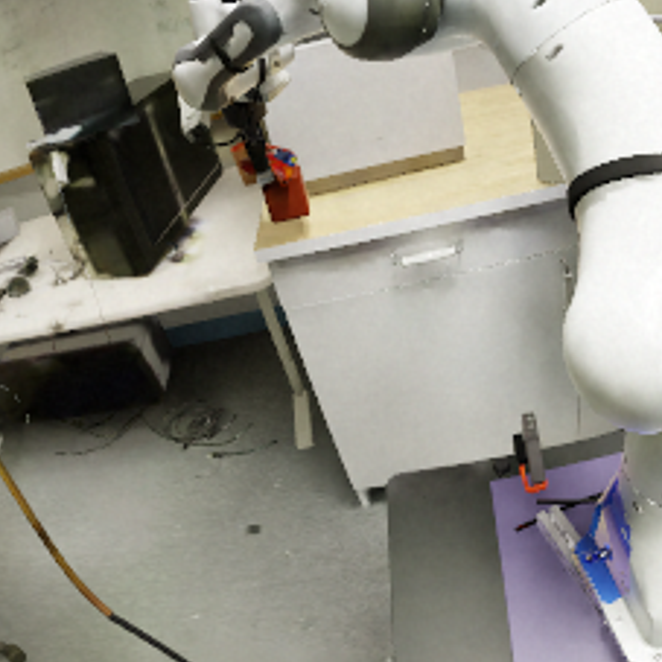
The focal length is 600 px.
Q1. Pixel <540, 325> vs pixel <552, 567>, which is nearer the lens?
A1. Pixel <552, 567>.

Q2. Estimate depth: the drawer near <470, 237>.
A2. 110 cm.

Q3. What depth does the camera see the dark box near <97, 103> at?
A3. 125 cm.

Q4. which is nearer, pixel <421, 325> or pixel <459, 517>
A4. Pixel <459, 517>.

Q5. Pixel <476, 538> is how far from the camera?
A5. 66 cm.

